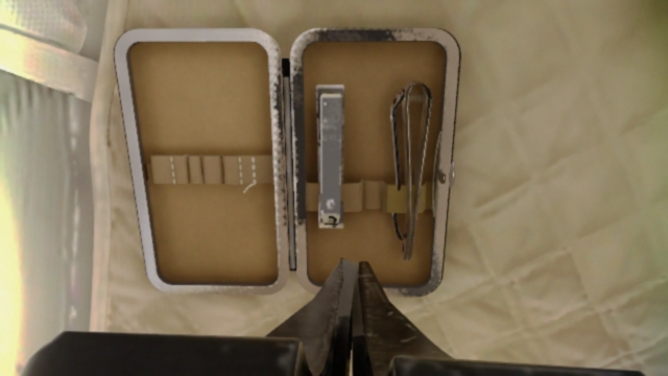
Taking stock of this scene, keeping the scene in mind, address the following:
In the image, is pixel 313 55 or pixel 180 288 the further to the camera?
pixel 180 288

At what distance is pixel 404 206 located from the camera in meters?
0.178

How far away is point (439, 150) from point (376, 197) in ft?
0.100

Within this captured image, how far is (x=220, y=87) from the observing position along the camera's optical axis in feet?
0.564

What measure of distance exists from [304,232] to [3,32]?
0.467ft

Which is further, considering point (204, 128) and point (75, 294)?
point (75, 294)

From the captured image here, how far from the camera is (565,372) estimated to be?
0.034 metres

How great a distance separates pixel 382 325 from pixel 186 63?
0.125 meters

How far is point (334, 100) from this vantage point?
0.168m

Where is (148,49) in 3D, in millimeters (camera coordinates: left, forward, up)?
(68, 168, 51)

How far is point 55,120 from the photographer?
19.4 centimetres

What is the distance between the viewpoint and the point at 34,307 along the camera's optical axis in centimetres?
22.5

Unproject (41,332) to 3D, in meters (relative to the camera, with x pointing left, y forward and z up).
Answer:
(0.146, 0.229, -0.072)

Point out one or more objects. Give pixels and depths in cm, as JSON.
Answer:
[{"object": "small silver nail clipper", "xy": [327, 201], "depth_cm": 17.5}]

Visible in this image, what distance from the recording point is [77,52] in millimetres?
185

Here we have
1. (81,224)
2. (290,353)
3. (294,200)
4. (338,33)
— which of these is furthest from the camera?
(81,224)

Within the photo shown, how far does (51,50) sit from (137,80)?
0.043 meters

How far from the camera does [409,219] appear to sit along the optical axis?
0.581 ft
